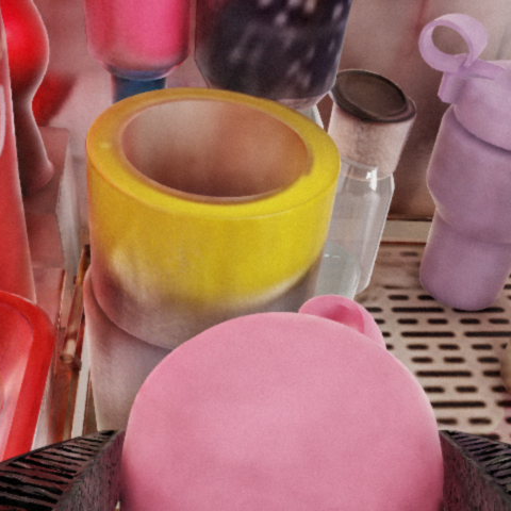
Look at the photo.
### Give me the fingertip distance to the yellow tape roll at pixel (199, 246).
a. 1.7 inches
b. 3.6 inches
b

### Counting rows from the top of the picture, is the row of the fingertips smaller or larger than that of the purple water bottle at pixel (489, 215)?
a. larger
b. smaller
a

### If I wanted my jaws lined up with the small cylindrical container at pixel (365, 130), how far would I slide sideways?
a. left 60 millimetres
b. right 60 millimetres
b

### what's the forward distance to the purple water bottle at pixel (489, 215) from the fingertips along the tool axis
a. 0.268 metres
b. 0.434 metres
a

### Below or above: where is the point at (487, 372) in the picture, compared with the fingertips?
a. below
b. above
b

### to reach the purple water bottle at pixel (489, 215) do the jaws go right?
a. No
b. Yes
b

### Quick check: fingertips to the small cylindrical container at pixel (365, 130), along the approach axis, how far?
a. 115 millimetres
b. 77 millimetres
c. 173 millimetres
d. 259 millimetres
d

